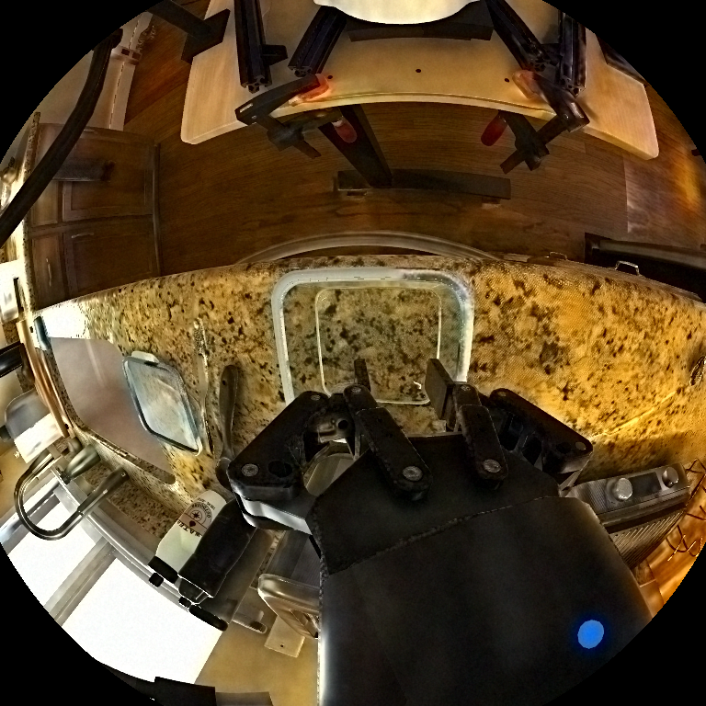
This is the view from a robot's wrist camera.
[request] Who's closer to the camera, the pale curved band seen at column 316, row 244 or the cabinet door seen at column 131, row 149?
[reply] Should be the pale curved band.
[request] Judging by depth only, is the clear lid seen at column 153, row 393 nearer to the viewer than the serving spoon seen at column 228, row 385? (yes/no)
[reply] No
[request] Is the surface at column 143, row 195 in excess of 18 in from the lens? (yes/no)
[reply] Yes
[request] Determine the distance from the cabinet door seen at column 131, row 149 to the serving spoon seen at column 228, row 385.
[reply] 63.7 in or so.
